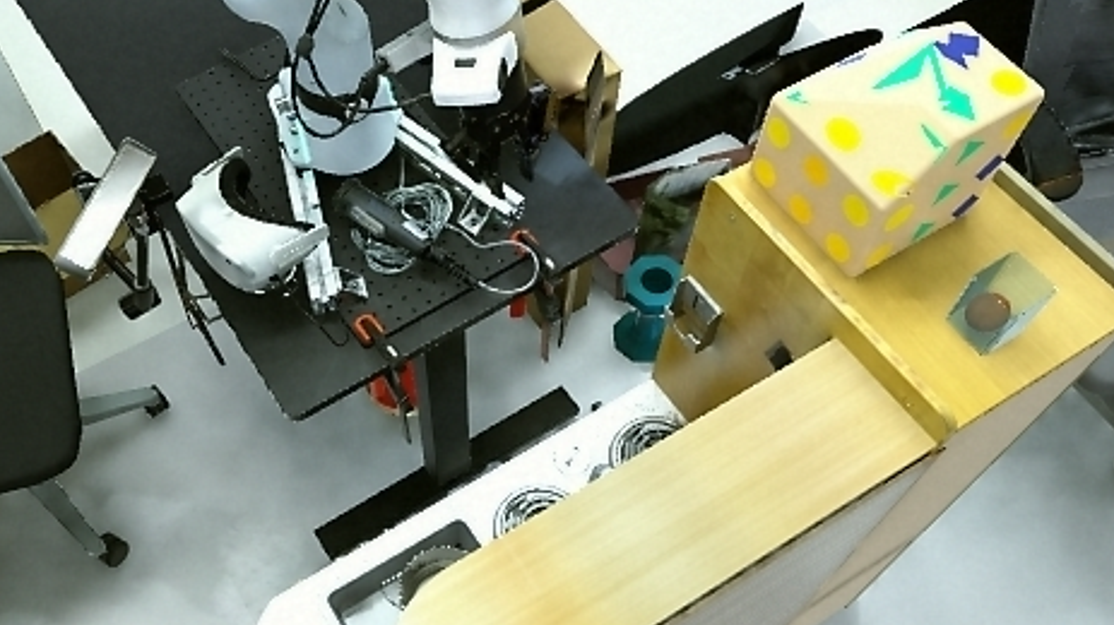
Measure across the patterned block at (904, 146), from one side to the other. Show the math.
Physical size ≈ 20.9 cm
Edge pixels: (853, 55), (948, 223)
Size in pixels = √((948 − 853)² + (223 − 55)²) = 193 px
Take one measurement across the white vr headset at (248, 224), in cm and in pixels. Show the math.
Physical size ≈ 18.8 cm
Edge pixels: (197, 174), (291, 267)
Size in pixels = √((291 − 197)² + (267 − 174)²) = 132 px
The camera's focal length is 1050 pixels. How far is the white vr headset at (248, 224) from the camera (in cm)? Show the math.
Distance from the camera = focal length × physical size / size in pixels = 1050 × 18.8 / 132 = 149.5 cm
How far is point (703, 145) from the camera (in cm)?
251.7
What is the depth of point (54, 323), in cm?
179.6
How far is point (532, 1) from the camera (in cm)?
160.1
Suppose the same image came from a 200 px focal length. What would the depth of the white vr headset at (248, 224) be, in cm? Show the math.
Distance from the camera = focal length × physical size / size in pixels = 200 × 18.8 / 132 = 28.5 cm
